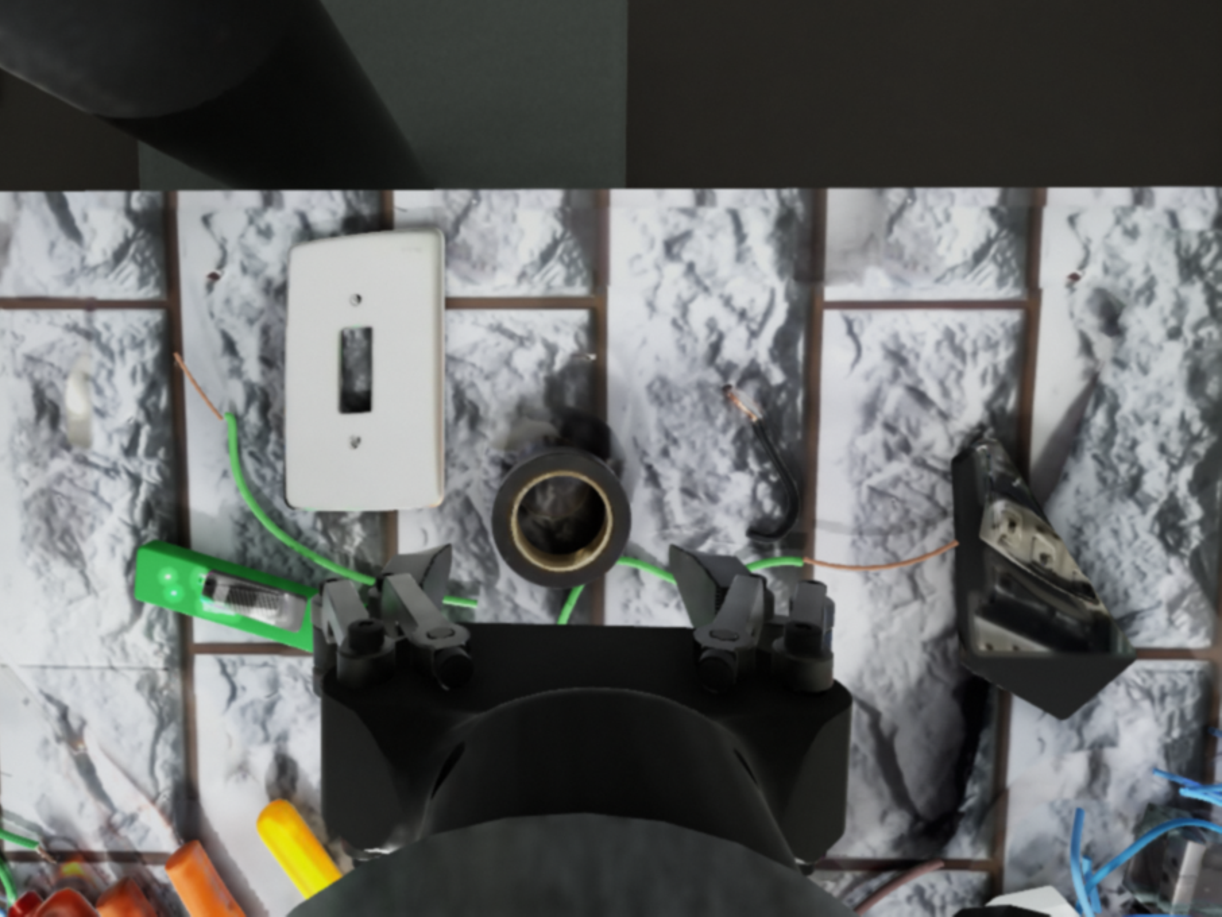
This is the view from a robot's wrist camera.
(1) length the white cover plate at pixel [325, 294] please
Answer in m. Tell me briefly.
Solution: I'd guess 0.118 m.
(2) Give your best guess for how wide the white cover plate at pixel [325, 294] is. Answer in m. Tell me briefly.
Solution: About 0.068 m, judging by the image.
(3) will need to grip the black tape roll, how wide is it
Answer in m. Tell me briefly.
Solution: Looks like 0.058 m.
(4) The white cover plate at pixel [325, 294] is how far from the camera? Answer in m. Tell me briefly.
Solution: 0.279 m, roughly.
